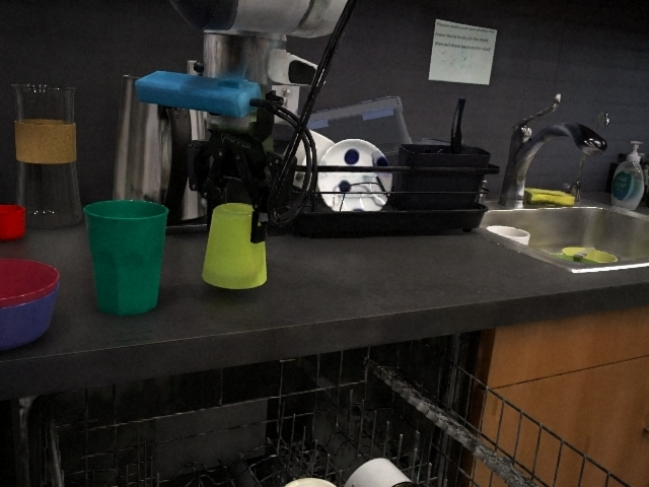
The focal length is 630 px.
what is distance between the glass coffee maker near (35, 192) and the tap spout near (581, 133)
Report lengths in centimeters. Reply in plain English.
The distance separating the glass coffee maker near (35, 192) and the tap spout near (581, 133) is roughly 95.7 cm.

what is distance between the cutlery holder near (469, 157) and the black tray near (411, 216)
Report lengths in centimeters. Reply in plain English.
The distance separating the cutlery holder near (469, 157) and the black tray near (411, 216) is roughly 14.1 cm.

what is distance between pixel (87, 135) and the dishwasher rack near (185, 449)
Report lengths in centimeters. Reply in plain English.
The distance separating pixel (87, 135) and the dishwasher rack near (185, 449) is roughly 58.5 cm.

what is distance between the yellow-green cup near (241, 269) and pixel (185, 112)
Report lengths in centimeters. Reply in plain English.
The distance separating the yellow-green cup near (241, 269) and pixel (185, 112) is roughly 31.3 cm.

